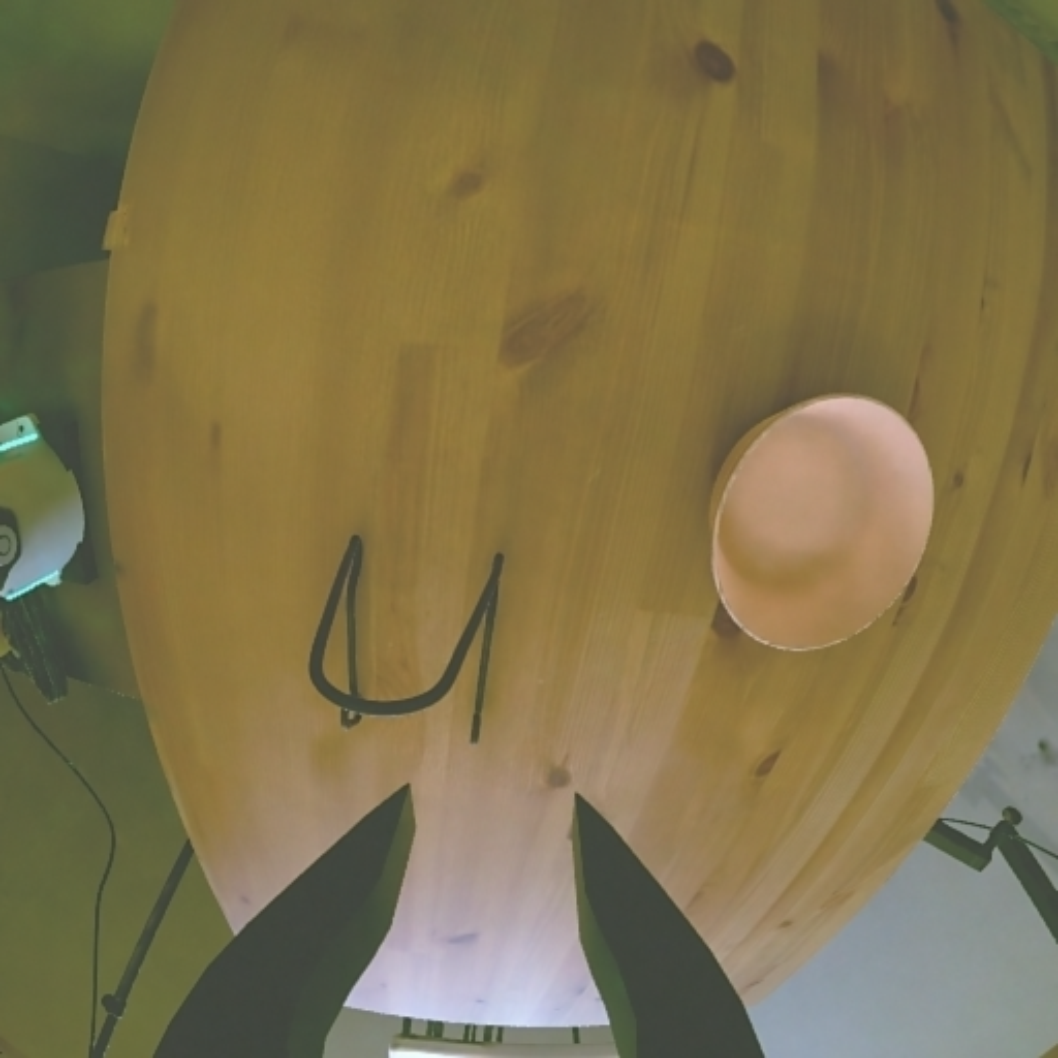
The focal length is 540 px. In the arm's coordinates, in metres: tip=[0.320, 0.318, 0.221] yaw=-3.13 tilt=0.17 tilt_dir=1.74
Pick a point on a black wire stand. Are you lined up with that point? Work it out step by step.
Black wire stand: at (335, 695)
Spot straight below the gripper: (502, 555)
Error right in the picture ≈ -0.047 m
Error up in the picture ≈ 0.007 m (measured in the arm's xy plane; from this camera angle, the point appears below the landing spot)
Picture right, in the arm's axes = (cos(yaw), sin(yaw)) = (cos(-3.13), sin(-3.13)) = (-1.000, -0.012)
Picture up, in the arm's axes = (-sin(yaw), cos(yaw)) = (0.012, -1.000)
Move = error right * picture right + error up * picture up = -0.047 * (-1.000, -0.012) + 0.007 * (0.012, -1.000) = (0.047, -0.006) m
New position = tip + move = (0.320, 0.318) + (0.047, -0.006) = (0.367, 0.312) m
Length of the move = sqrt(0.047^2 + (-0.006)^2) = 0.047 m
Lined up (within 0.02 m)? 0.047 >= 0.02, so no
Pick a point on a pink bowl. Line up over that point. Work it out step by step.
Pink bowl: at (827, 523)
Spot straight below the gripper: (502, 555)
Error right in the picture ≈ 0.182 m
Error up in the picture ≈ 0.013 m
Picture right, in the arm's axes = (cos(yaw), sin(yaw)) = (cos(-3.13), sin(-3.13)) = (-1.000, -0.012)
Picture up, in the arm's axes = (-sin(yaw), cos(yaw)) = (0.012, -1.000)
Move = error right * picture right + error up * picture up = 0.182 * (-1.000, -0.012) + 0.013 * (0.012, -1.000) = (-0.182, -0.015) m
New position = tip + move = (0.320, 0.318) + (-0.182, -0.015) = (0.138, 0.303) m
Length of the move = sqrt((-0.182)^2 + (-0.015)^2) = 0.183 m
Lined up before the move (within 0.02 m)? 0.183 >= 0.02, so no
